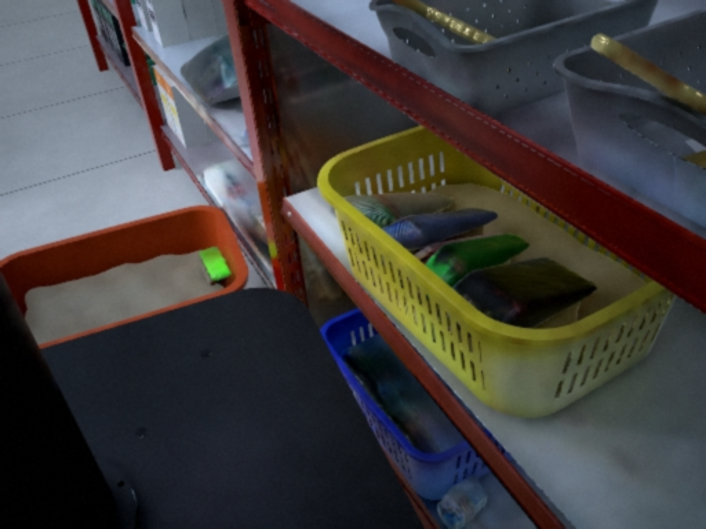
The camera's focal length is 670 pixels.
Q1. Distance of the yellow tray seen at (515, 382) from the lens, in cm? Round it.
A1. 60 cm or so.

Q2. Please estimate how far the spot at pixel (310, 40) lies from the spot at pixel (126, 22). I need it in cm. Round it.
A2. I get 128 cm.

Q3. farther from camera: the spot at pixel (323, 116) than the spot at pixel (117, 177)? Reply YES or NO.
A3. NO

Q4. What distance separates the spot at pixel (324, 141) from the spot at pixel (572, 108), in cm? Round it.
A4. It's about 70 cm.

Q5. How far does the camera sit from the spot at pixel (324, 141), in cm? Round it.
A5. Around 107 cm.

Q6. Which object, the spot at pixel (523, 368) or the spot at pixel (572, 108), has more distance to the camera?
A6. The more distant is the spot at pixel (523, 368).

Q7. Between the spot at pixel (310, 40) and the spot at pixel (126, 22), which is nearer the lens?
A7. Should be the spot at pixel (310, 40).

